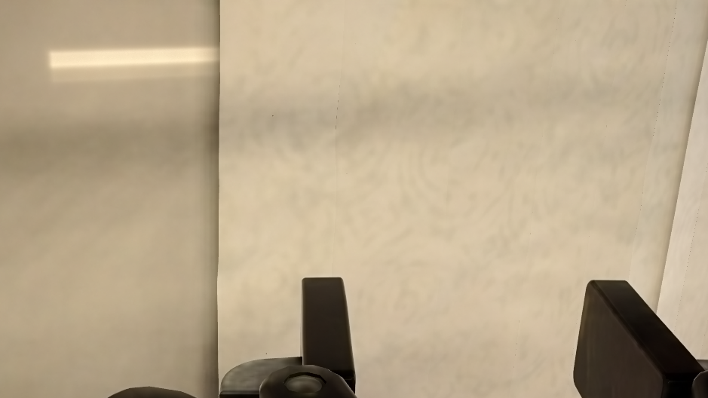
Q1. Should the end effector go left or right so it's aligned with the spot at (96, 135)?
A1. left

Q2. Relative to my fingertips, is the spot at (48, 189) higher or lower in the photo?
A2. higher

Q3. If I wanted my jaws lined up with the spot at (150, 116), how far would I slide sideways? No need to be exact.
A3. left 0.06 m

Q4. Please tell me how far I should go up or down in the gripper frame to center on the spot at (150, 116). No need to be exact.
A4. up 0.03 m

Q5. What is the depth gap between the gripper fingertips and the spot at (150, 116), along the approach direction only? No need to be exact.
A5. 0.05 m

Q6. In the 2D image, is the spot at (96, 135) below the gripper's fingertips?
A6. no

